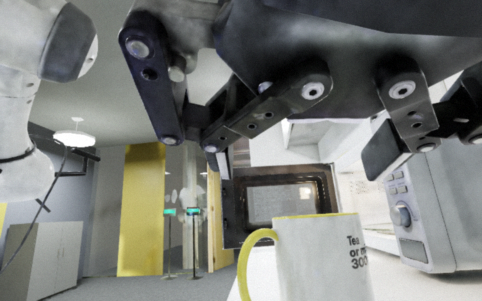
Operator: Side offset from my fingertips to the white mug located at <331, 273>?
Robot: Right 31 millimeters
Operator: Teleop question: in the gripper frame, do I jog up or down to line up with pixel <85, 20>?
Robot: Up
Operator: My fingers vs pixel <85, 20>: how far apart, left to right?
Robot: Left 228 millimeters
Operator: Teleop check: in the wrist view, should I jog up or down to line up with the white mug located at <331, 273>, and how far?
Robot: Down 58 millimeters
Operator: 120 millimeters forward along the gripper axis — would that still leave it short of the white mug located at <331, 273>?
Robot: No
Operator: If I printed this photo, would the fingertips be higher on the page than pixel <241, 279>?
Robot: Yes
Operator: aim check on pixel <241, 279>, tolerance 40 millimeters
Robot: No
